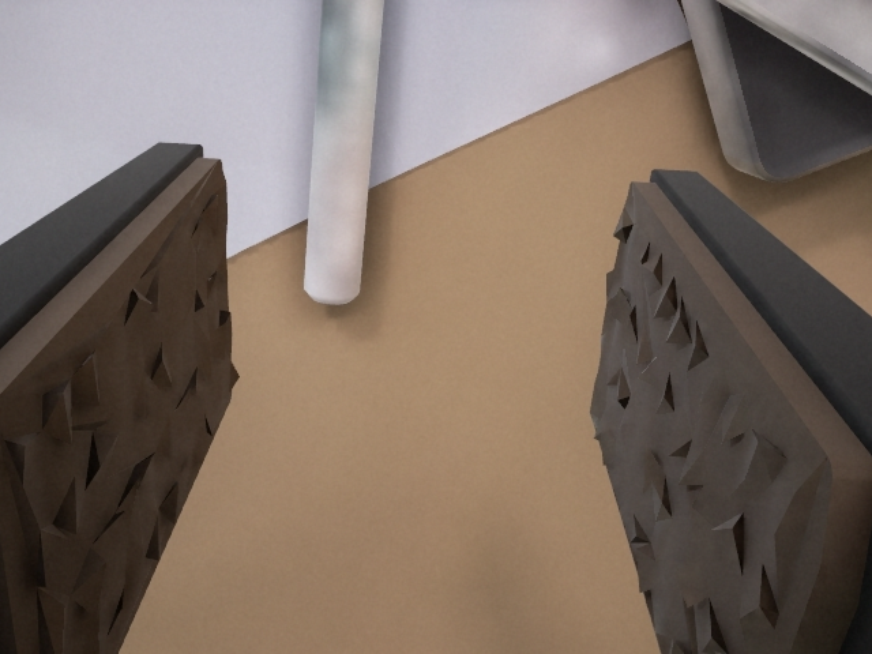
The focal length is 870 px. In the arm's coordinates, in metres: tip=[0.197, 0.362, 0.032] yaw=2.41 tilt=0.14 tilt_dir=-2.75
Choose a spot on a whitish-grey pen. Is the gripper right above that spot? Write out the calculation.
Whitish-grey pen: pixel (356, 109)
Going straight down, the gripper lands at: (401, 171)
Offset right in the image ≈ -0.008 m
Offset up in the image ≈ 0.010 m
Image right, in the arm's axes = (cos(yaw), sin(yaw)) = (cos(2.41), sin(2.41)) = (-0.744, 0.668)
Image up, in the arm's axes = (-sin(yaw), cos(yaw)) = (-0.668, -0.744)
Move = offset right * image right + offset up * image up = -0.008 * (-0.744, 0.668) + 0.010 * (-0.668, -0.744) = (-0.001, -0.013) m
Target = tip + move = (0.197, 0.362) + (-0.001, -0.013) = (0.196, 0.349) m
Distance to move = sqrt((-0.001)^2 + (-0.013)^2) = 0.013 m
Lined up (within 0.02 m)? 0.013 < 0.02, so yes
